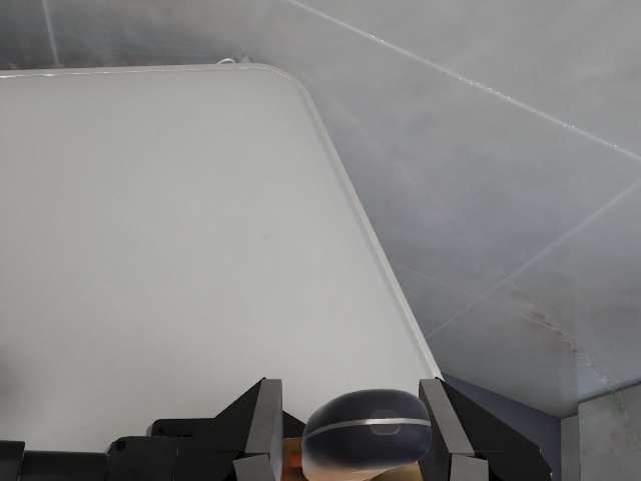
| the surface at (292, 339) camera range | 448 millimeters |
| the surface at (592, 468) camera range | 1072 millimeters |
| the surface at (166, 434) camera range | 251 millimeters |
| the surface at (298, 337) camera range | 451 millimeters |
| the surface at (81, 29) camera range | 693 millimeters |
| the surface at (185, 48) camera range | 672 millimeters |
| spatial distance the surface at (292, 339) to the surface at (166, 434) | 204 millimeters |
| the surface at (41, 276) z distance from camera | 411 millimeters |
